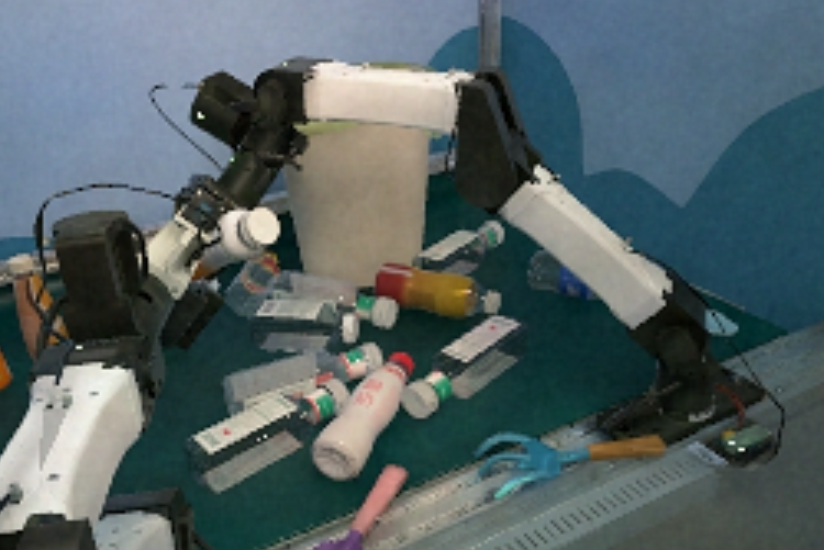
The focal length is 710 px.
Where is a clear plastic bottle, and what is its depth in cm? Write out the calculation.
Pixel: (235, 462)
Endpoints: (188, 473), (335, 400)
Apparent size = √((335 − 188)² + (473 − 400)²) = 164 px
Physical size ≈ 18.7 cm
Distance = focal length × physical size ÷ apparent size = 710 × 18.7 ÷ 164 = 81.0 cm
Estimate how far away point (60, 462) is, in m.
0.36
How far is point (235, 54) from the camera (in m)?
1.20
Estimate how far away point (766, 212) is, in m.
1.00
